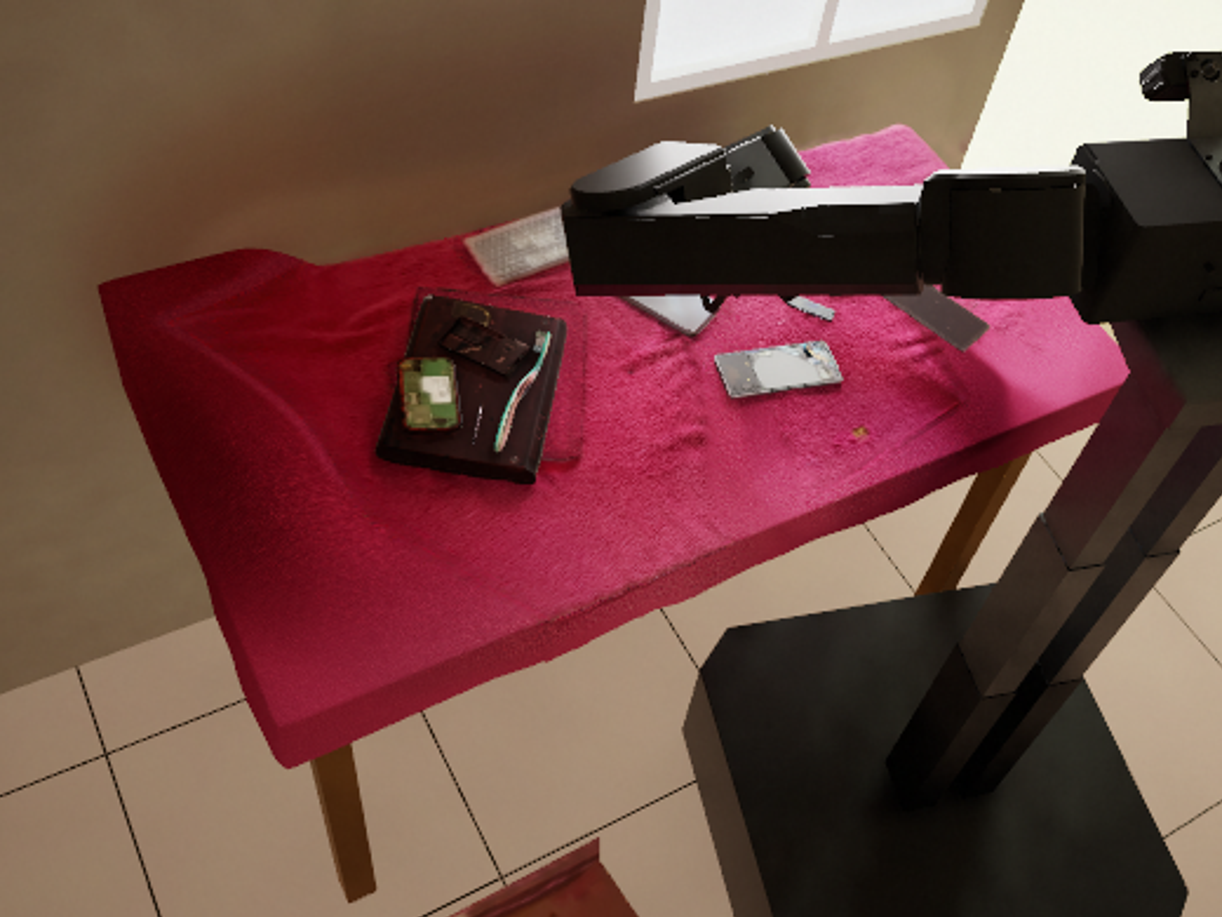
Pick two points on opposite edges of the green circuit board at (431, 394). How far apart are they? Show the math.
Physical span ≈ 6.6 cm
Opposite edges: (399, 398), (457, 391)
Apparent span = sqrt((457 - 399)^2 + (398 - 391)^2) = 58 px
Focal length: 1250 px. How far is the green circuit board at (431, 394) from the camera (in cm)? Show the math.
Distance = focal length * physical span / apparent span = 1250 * 6.6 / 58 = 142.2 cm
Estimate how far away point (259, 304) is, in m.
1.458
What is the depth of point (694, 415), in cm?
153.5
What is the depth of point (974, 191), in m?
1.029
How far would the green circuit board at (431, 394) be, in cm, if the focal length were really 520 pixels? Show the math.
Distance = focal length * physical span / apparent span = 520 * 6.6 / 58 = 59.2 cm
